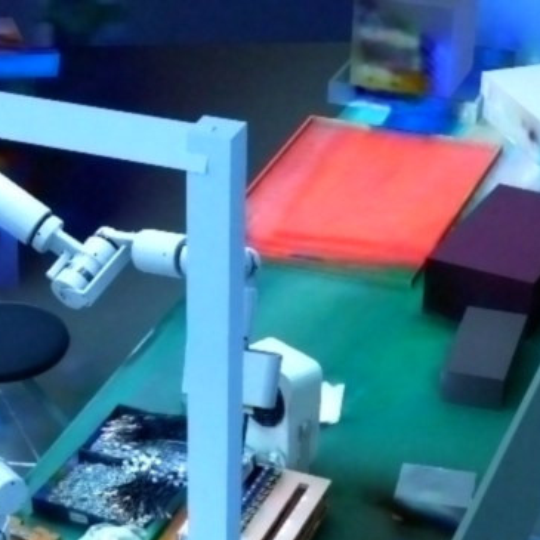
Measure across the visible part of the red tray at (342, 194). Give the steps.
Real span ≈ 50.3 cm
Edges: (250, 185), (459, 217)
Span in pixels = √((459 − 250)² + (217 − 185)²) = 211 px
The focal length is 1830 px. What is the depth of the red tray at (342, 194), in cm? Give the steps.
Depth = focal length × real span / span in pixels = 1830 × 50.3 / 211 = 436.3 cm
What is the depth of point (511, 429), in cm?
280.5
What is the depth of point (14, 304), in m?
4.444
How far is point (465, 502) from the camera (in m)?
3.137
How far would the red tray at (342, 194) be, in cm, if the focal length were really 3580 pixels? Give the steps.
Depth = focal length × real span / span in pixels = 3580 × 50.3 / 211 = 853.4 cm
